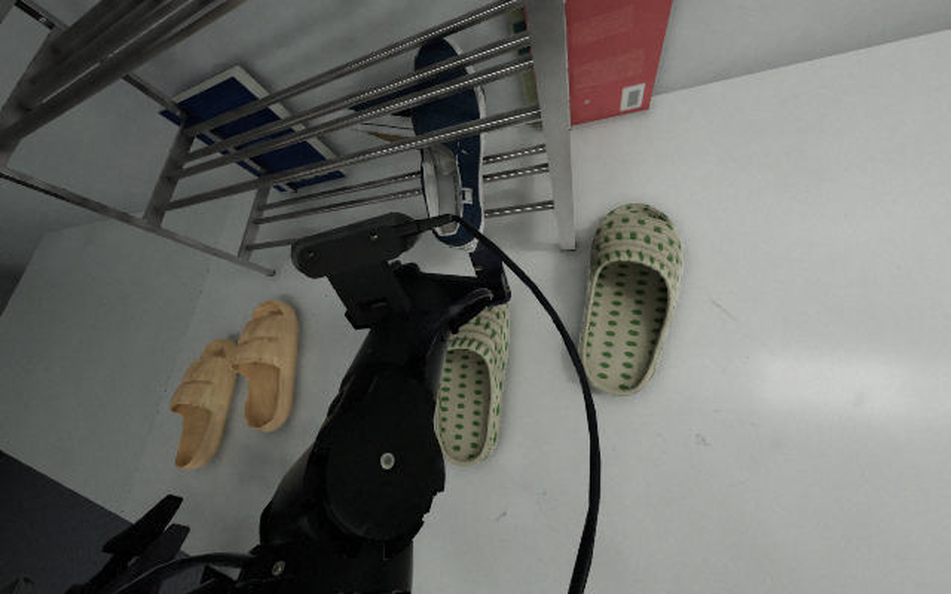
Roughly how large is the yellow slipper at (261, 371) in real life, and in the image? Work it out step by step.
True size: about 24.9 cm
Edge pixels: (256, 430), (268, 300)
Size in the image = sqrt((268 - 256)^2 + (430 - 300)^2) = 131 px
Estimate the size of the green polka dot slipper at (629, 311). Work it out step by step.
True size: about 25.1 cm
Edge pixels: (619, 396), (644, 203)
Size in the image = sqrt((644 - 619)^2 + (396 - 203)^2) = 195 px
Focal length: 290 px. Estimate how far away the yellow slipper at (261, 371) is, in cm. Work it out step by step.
Distance = focal length * true size / size in the image = 290 * 24.9 / 131 = 55.1 cm
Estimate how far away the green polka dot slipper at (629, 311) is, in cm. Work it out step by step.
Distance = focal length * true size / size in the image = 290 * 25.1 / 195 = 37.3 cm
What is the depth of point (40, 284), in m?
1.156
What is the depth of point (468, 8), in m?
0.363
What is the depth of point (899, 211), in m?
0.307
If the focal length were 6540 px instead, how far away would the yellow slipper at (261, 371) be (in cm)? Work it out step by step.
Distance = focal length * true size / size in the image = 6540 * 24.9 / 131 = 1243.1 cm
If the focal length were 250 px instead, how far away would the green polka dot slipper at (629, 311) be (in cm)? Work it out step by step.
Distance = focal length * true size / size in the image = 250 * 25.1 / 195 = 32.2 cm
